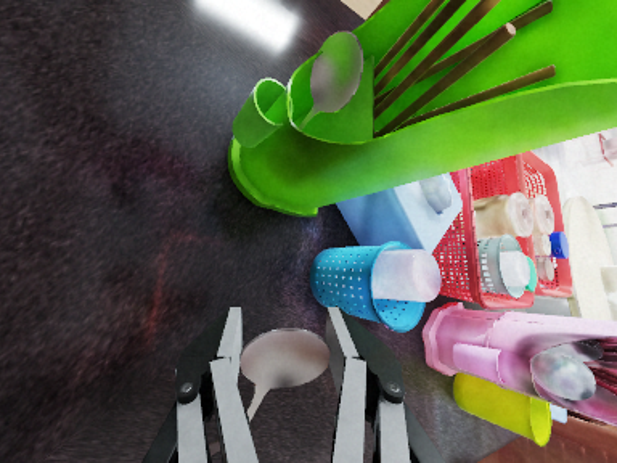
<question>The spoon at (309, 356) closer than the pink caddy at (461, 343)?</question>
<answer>yes</answer>
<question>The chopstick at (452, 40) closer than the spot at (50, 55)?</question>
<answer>yes</answer>
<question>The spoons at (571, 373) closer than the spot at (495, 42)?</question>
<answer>no</answer>
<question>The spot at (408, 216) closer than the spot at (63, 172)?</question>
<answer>no</answer>
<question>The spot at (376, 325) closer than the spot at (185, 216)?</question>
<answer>no</answer>
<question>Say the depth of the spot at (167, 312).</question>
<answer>22.3 cm</answer>
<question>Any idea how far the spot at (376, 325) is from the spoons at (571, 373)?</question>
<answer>21.4 cm</answer>
